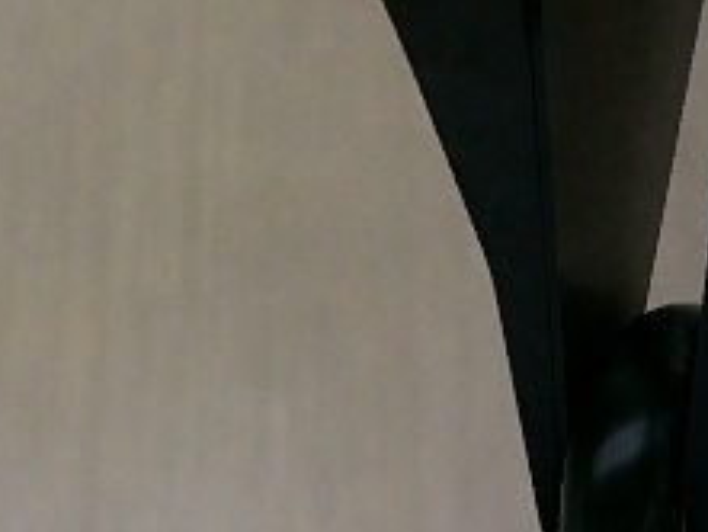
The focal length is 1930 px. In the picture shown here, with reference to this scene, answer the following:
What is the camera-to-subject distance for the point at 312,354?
363 mm

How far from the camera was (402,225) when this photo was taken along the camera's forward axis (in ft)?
1.205

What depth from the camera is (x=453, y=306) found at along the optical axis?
0.359m

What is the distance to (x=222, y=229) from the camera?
1.238ft

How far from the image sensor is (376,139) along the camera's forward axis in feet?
1.231

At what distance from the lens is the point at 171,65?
39.4 centimetres

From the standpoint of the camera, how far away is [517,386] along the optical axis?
0.625 feet

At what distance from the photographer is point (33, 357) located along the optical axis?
379 millimetres

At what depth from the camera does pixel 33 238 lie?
1.274ft

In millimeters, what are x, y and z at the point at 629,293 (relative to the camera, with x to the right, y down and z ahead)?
(29, 3, 205)
